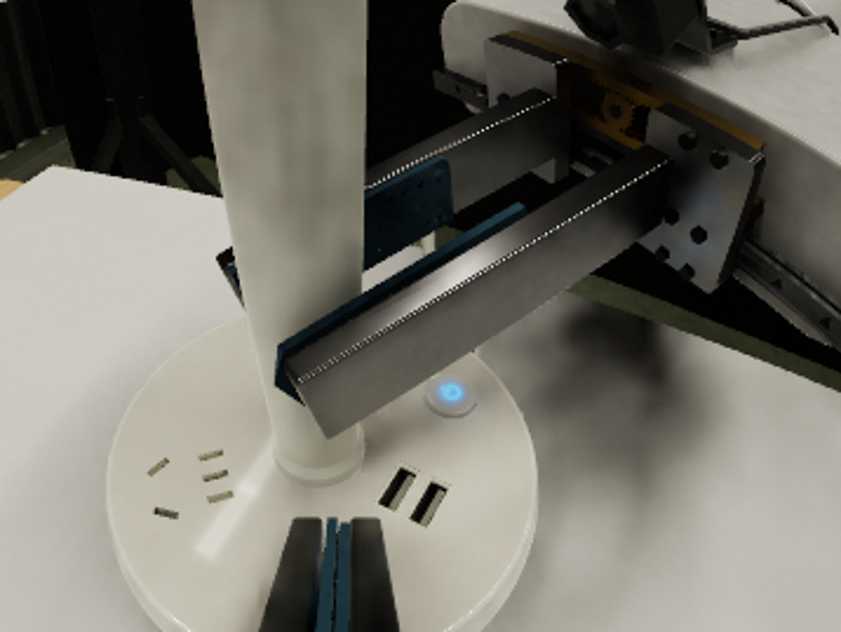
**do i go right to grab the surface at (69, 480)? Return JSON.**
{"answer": false}

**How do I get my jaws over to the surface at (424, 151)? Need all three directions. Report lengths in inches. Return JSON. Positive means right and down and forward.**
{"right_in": 1, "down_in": -3, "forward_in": 1}

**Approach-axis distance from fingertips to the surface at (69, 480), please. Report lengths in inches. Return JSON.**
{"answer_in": 2}

